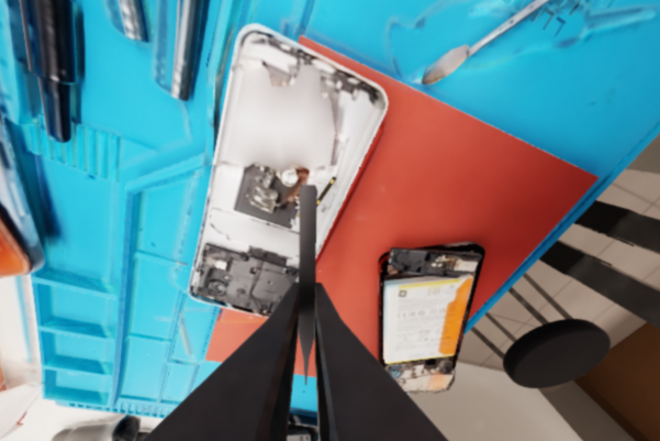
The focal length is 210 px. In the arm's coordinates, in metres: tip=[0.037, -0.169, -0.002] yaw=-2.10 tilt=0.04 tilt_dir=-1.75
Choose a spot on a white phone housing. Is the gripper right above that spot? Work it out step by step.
White phone housing: pixel (281, 88)
Going straight down, the gripper lands at: (306, 248)
Error right in the picture: about -0.014 m
Error up in the picture: about 0.093 m
Picture right, in the arm's axes = (cos(yaw), sin(yaw)) = (cos(-2.10), sin(-2.10)) = (-0.505, -0.863)
Picture up, in the arm's axes = (-sin(yaw), cos(yaw)) = (0.863, -0.505)
Move = error right * picture right + error up * picture up = -0.014 * (-0.505, -0.863) + 0.093 * (0.863, -0.505) = (0.087, -0.035) m
Goal = tip + move = (0.037, -0.169) + (0.087, -0.035) = (0.124, -0.204) m
Length of the move = sqrt(0.087^2 + (-0.035)^2) = 0.094 m
Lined up (within 0.02 m)? 0.094 >= 0.02, so no
